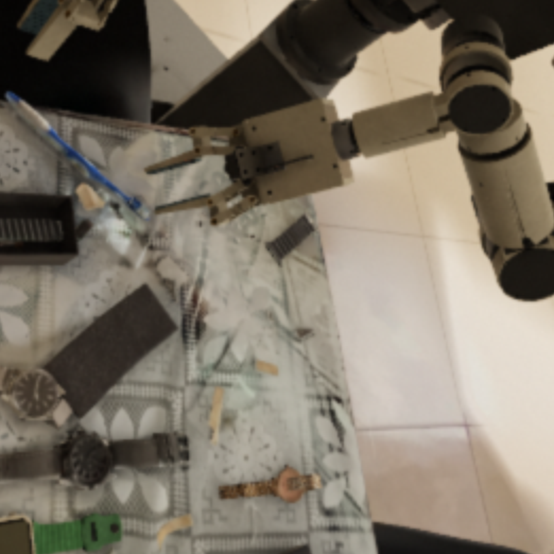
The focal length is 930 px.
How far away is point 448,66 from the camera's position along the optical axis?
81.7cm

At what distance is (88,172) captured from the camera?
93.5 centimetres

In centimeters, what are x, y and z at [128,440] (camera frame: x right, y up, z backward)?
(-13.7, -14.7, -88.3)

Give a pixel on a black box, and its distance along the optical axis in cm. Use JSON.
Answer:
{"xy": [20, 204], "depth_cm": 88.4}

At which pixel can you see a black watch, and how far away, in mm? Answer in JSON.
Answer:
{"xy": [75, 457], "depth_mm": 844}

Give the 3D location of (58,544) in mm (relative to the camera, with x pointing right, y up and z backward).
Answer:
(-186, -222, -824)

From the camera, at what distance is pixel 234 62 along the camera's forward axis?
1.37 metres

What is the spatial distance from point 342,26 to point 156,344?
0.56 metres

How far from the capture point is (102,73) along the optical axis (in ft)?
3.97

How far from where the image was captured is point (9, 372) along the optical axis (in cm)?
82.8

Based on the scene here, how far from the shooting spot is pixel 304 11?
1304mm

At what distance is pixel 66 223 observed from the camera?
895mm

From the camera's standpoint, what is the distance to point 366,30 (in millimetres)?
1245
